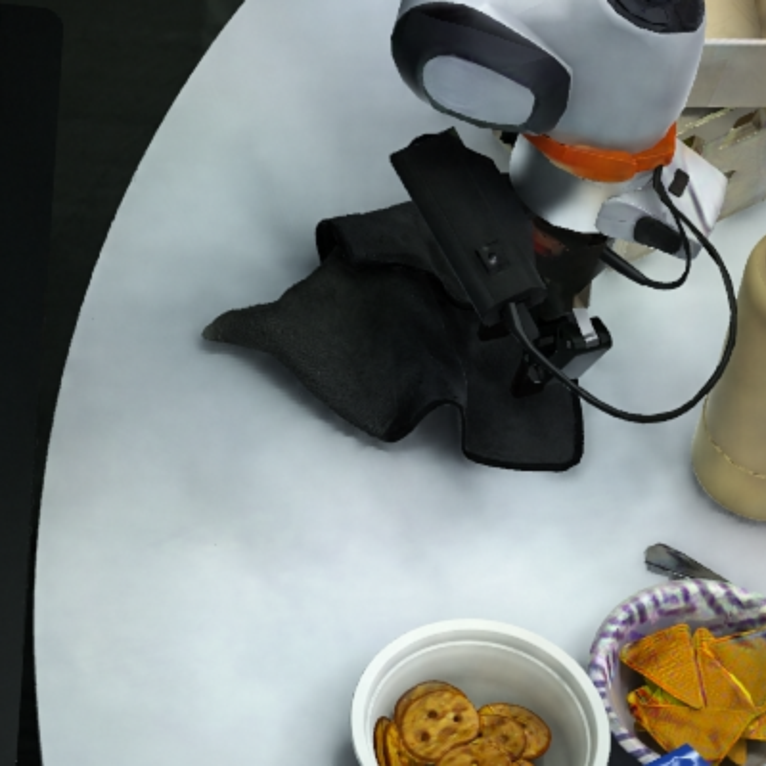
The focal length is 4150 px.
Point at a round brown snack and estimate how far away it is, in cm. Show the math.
Position in the image: (516, 730)
Edge pixels: (481, 727), (526, 745)
Apparent size = √((526 − 481)² + (745 − 727)²) = 48 px
True size ≈ 3.1 cm
Depth = focal length × true size / apparent size = 4150 × 3.1 / 48 = 268.0 cm
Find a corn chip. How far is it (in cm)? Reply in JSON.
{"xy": [747, 657], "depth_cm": 254.7}
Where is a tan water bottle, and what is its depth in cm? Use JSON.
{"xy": [745, 452], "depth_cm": 259.3}
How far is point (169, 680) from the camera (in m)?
2.524
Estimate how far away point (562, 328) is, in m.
2.565
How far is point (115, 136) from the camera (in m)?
3.755
